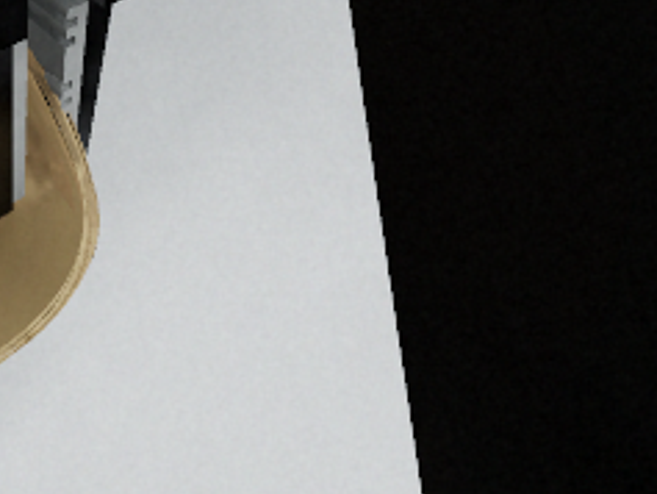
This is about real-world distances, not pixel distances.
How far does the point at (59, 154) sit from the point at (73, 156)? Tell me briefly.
~0.3 centimetres

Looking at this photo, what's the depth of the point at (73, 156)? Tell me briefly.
That's 12.0 centimetres.

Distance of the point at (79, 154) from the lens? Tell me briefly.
The depth is 12.1 centimetres.

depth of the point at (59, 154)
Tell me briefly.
Looks like 12.0 centimetres.

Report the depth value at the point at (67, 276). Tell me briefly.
Somewhere near 12.2 centimetres.

